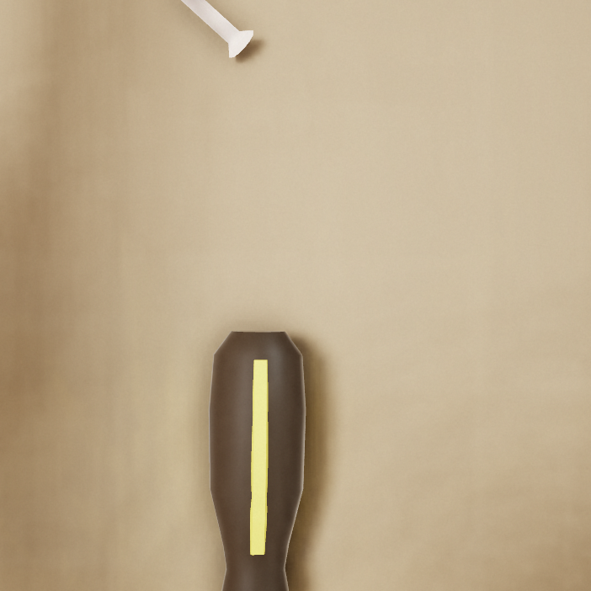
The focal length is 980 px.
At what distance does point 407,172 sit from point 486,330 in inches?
1.97

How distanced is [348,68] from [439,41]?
0.093 feet

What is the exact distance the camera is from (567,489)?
279 mm

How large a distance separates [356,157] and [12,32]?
9.8cm

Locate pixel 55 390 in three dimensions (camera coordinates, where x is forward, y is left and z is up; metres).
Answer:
(0.257, 0.062, -0.025)

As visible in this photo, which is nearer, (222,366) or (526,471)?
(222,366)

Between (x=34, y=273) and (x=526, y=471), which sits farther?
(x=526, y=471)

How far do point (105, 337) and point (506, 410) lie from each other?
0.371 feet

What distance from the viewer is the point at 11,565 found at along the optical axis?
0.25 meters

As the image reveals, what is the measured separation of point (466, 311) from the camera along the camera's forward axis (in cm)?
27.6

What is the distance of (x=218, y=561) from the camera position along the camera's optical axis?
26.3 cm

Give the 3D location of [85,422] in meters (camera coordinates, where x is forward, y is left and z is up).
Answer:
(0.258, 0.055, -0.033)

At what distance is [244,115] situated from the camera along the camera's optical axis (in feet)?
0.88

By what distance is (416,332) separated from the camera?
0.897ft

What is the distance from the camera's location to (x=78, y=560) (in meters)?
0.26

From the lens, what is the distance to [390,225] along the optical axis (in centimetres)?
27.3

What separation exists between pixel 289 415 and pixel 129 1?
119mm

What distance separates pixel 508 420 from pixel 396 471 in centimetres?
3.5

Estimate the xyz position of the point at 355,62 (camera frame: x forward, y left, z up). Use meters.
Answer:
(0.273, -0.017, 0.065)

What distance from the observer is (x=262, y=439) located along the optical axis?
9.45 inches

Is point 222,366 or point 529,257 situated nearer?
point 222,366
